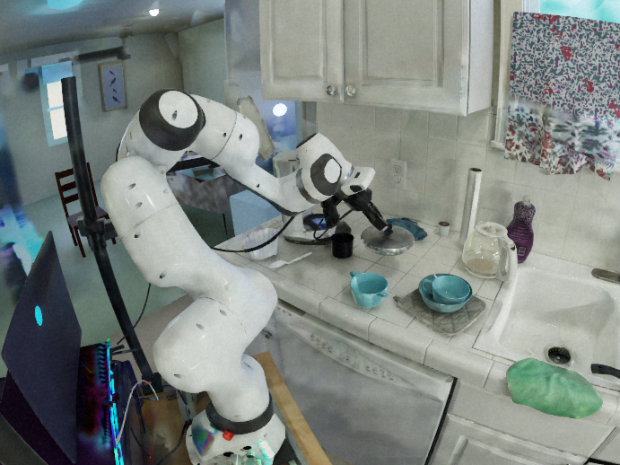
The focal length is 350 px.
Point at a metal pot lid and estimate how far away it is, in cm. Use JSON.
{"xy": [398, 240], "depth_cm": 98.2}
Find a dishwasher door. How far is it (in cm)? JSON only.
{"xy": [388, 432], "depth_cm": 92.4}
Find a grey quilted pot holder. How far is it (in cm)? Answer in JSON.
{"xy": [449, 325], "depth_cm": 79.8}
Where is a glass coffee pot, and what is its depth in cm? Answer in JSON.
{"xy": [488, 247], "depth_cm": 95.2}
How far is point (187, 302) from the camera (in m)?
2.289
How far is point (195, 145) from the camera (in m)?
0.598
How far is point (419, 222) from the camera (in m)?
1.380
